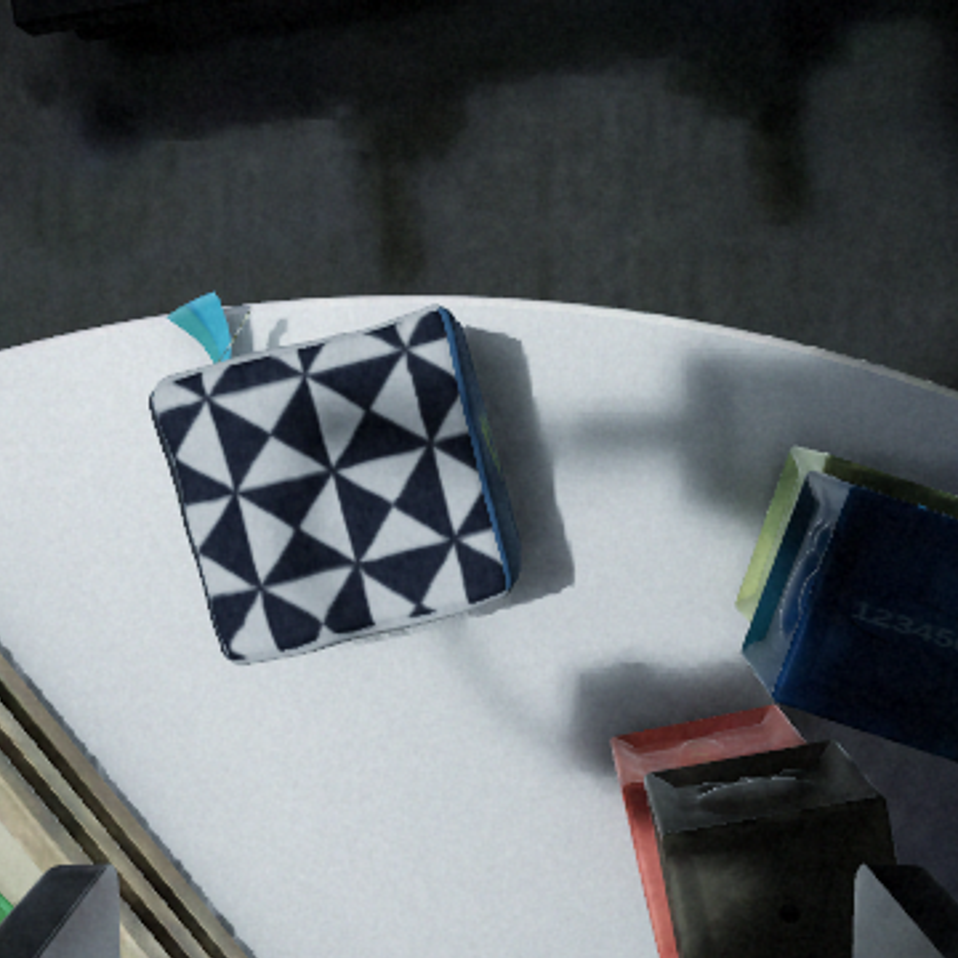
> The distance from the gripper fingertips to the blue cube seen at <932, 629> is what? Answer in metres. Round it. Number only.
0.20
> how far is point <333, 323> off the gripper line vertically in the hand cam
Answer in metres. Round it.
up 0.08
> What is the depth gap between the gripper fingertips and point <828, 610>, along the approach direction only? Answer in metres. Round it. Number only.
0.17
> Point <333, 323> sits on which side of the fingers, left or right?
left
